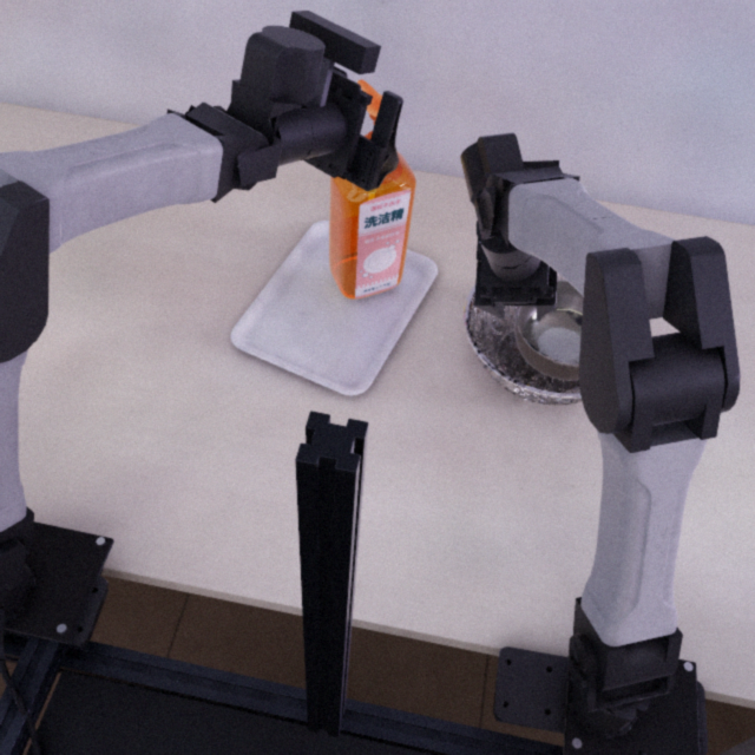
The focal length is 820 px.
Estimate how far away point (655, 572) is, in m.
0.633
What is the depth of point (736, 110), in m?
1.069
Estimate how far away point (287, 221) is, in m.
1.172
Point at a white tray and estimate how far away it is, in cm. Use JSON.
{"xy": [358, 347], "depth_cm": 104.5}
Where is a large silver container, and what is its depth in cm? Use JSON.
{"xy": [497, 374], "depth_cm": 93.6}
